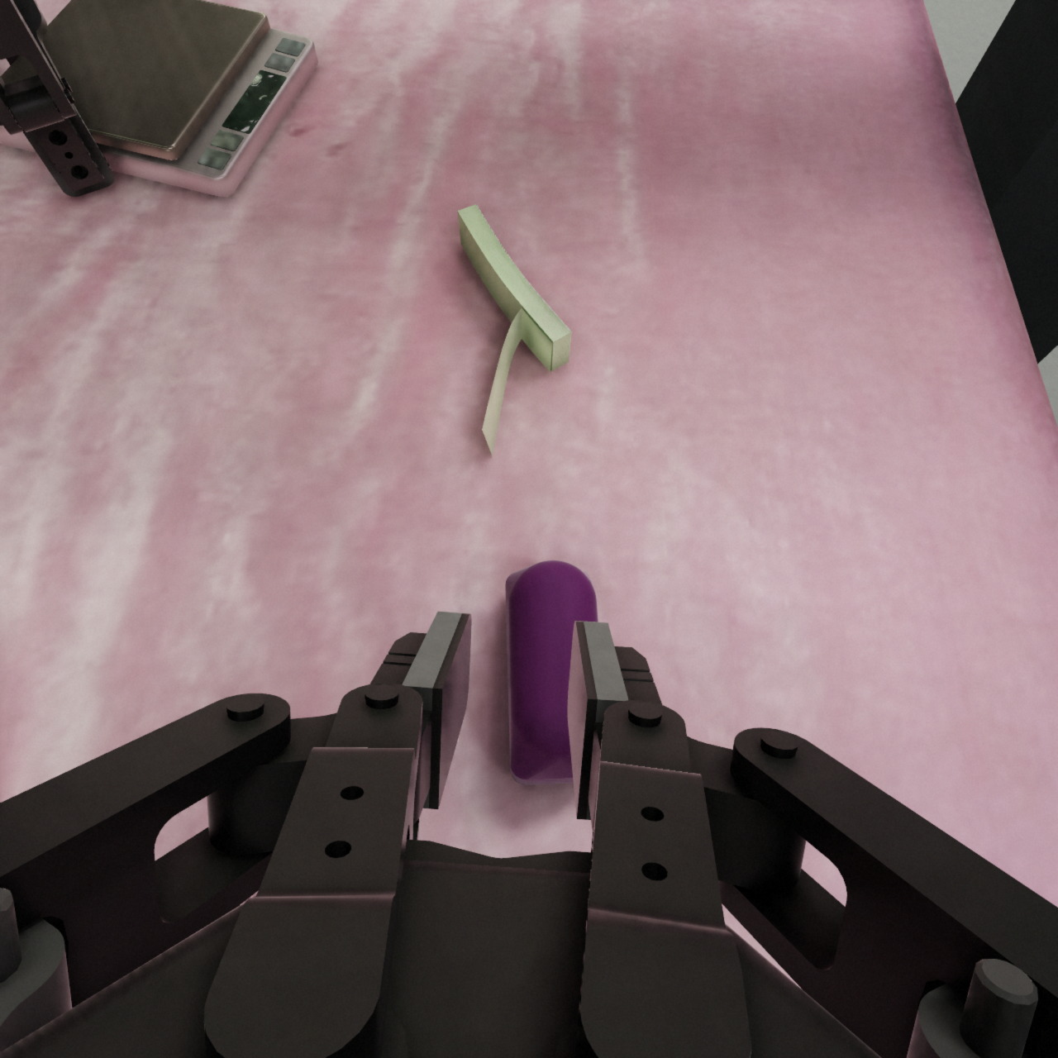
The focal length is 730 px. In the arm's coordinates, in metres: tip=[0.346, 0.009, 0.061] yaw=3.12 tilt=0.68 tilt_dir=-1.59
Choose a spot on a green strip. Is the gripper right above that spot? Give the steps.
Green strip: at (523, 331)
Where the gripper would land: (517, 721)
Gap right in the picture ~ -0.009 m
Gap up in the picture ~ 0.156 m
Picture right, in the arm's axes = (cos(yaw), sin(yaw)) = (cos(3.12), sin(3.12)) = (-1.000, 0.022)
Picture up, in the arm's axes = (-sin(yaw), cos(yaw)) = (-0.022, -1.000)
Move = gap right * picture right + gap up * picture up = -0.009 * (-1.000, 0.022) + 0.156 * (-0.022, -1.000) = (0.006, -0.156) m
Target = tip + move = (0.346, 0.009) + (0.006, -0.156) = (0.352, -0.147) m
Distance to move = sqrt(0.006**2 + (-0.156)**2) = 0.156 m
Lined up (within 0.02 m)? 0.156 >= 0.02, so no
